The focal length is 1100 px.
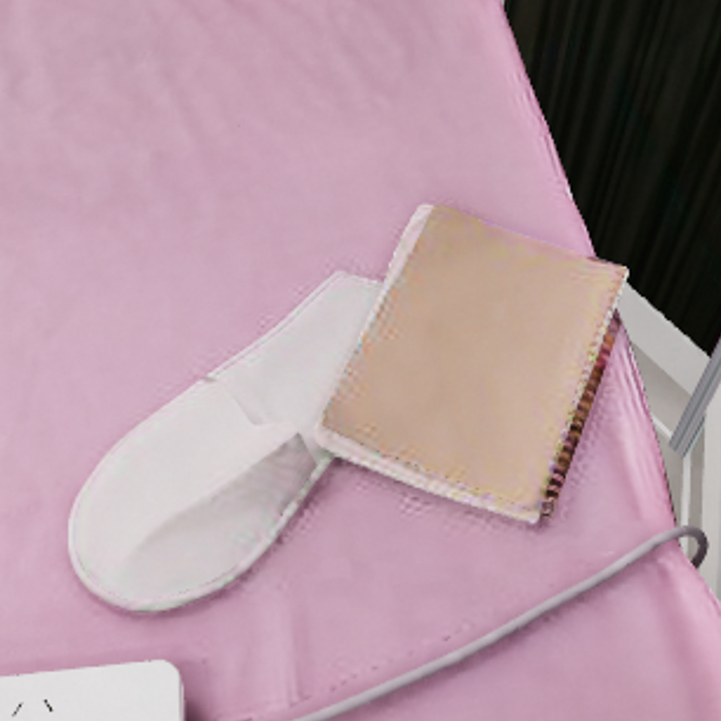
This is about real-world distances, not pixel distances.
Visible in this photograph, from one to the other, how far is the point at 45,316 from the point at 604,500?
0.369 meters

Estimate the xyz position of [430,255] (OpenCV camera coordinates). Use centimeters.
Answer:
(4.8, -7.0, 75.3)

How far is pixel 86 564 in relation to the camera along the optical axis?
60.8 centimetres

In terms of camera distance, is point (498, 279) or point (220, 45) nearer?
point (498, 279)

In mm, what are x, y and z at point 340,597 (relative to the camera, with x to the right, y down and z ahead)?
(-11, 132, 606)

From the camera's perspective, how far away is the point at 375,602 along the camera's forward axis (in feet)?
1.984

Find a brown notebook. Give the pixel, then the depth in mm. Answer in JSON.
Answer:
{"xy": [453, 408], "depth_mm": 676}

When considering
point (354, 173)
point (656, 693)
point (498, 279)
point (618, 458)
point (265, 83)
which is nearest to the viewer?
point (656, 693)

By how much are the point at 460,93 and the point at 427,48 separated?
5.8 centimetres

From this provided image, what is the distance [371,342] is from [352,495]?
0.354 feet

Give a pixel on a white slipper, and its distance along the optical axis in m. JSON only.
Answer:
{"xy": [144, 538], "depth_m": 0.604}

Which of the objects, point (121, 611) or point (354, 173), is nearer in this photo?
point (121, 611)

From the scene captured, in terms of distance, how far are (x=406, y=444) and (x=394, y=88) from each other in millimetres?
342

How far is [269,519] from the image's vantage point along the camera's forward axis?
0.627 m

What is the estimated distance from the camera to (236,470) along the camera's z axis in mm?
616

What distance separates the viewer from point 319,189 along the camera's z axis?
0.806 m

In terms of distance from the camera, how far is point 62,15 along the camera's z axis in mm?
914

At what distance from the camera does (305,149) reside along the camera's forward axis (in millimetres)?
832

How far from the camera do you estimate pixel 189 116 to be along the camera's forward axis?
2.782 feet
